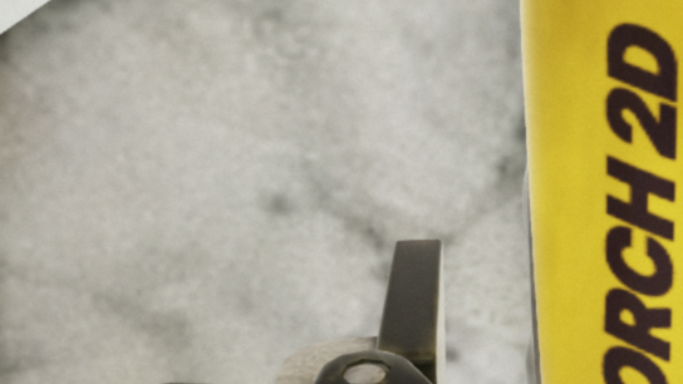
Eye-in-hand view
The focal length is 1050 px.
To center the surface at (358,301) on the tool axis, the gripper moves 50 millimetres left and 15 millimetres down.
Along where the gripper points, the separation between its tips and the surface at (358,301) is 22 millimetres.
